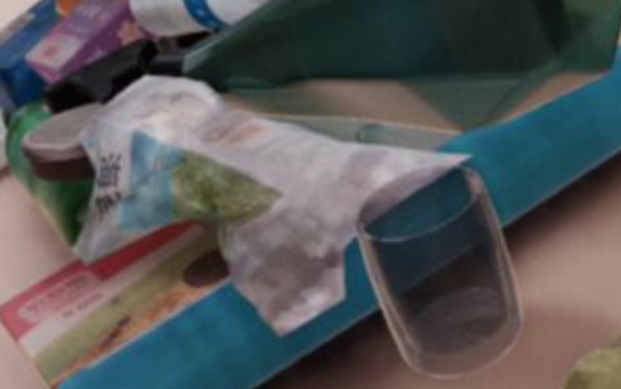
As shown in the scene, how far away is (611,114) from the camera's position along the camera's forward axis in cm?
51.1

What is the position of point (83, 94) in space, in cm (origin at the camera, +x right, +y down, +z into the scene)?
(-12.3, -5.4, 65.0)

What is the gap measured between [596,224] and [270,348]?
14.8 cm

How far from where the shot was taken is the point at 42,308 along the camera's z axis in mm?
554

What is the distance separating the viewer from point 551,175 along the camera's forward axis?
1.658 ft

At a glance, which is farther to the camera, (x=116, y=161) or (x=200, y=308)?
(x=116, y=161)

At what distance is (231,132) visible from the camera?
0.542 m

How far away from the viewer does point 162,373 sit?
457 millimetres

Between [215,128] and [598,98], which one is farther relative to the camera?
[215,128]

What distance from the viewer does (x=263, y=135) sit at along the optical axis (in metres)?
0.533

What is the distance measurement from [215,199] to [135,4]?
222 millimetres

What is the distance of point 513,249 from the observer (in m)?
0.504

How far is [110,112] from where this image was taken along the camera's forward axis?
0.570m

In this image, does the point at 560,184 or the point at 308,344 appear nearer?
the point at 308,344

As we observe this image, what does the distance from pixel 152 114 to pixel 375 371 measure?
0.579 feet

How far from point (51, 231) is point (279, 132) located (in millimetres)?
232

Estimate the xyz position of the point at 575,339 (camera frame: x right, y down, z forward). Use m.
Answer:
(0.099, 0.054, 0.436)
